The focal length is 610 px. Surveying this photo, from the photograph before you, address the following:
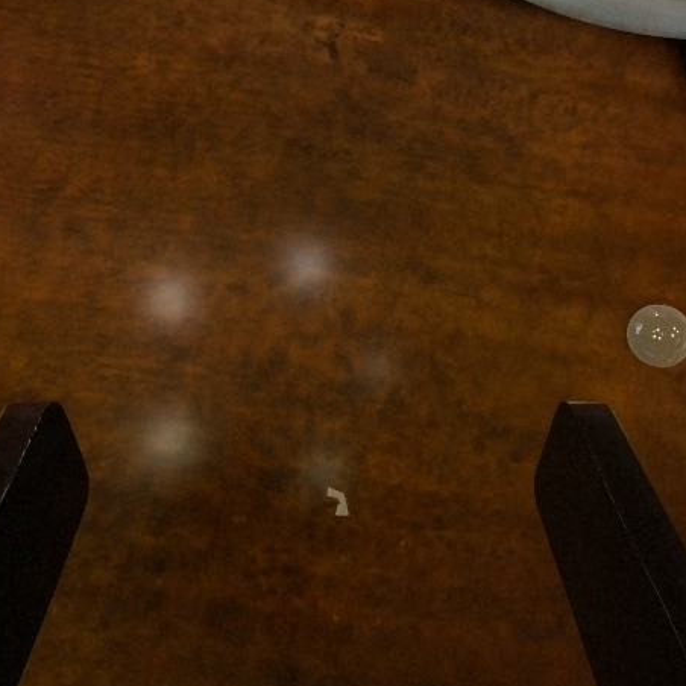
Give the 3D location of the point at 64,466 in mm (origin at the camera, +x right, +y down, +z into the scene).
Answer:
(-40, 18, 88)

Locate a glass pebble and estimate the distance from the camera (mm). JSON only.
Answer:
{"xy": [673, 342], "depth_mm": 203}

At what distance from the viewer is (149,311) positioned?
0.667 ft

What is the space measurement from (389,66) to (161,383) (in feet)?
0.46

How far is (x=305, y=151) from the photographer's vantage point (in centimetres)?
21.3

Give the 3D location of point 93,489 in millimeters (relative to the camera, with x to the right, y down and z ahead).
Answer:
(-80, 47, 196)

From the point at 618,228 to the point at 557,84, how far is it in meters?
0.06

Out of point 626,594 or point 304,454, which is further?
point 304,454

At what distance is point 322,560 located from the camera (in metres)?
0.20

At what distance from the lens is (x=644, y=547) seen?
70 mm

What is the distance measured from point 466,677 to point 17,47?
26.3 centimetres

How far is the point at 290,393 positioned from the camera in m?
0.20

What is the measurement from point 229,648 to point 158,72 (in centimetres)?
19.7

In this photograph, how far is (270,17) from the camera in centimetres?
21.8

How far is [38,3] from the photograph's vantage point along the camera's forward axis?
21.2cm

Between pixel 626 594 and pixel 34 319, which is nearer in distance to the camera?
pixel 626 594

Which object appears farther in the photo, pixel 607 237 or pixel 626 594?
pixel 607 237

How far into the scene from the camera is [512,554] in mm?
204
